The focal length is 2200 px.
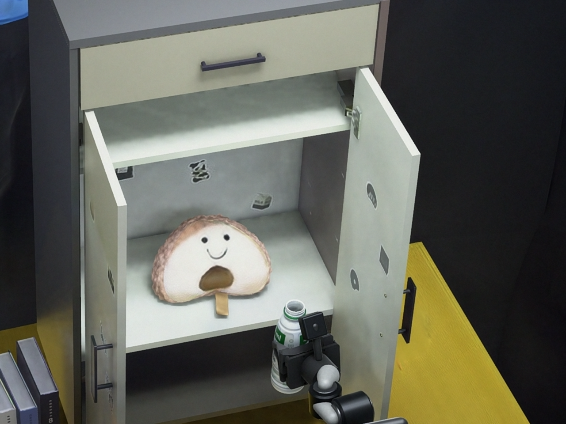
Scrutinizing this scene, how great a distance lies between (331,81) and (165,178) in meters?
0.430

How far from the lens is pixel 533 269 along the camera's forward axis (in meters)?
4.854

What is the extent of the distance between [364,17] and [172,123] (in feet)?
1.314

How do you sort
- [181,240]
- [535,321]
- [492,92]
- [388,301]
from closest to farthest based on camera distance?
1. [388,301]
2. [181,240]
3. [492,92]
4. [535,321]

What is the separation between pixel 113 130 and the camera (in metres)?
3.776

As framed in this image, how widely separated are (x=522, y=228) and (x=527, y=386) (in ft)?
1.479

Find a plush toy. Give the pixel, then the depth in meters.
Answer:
(203, 239), 4.041 meters

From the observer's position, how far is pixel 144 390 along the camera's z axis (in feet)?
13.779

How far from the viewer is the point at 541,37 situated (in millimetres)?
4455

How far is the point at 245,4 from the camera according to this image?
357.7 cm

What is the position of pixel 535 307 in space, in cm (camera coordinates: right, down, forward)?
(56.3, 21.4, 490.6)

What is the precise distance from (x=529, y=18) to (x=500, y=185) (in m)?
0.428

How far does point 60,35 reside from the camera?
3545 millimetres

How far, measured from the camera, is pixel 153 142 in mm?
3759

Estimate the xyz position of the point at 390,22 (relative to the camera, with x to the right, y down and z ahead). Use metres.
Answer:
(0.212, -0.374, 4.335)

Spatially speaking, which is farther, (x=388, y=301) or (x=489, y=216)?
(x=489, y=216)

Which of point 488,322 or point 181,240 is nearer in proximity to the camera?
point 181,240

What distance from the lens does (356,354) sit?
4.024 meters
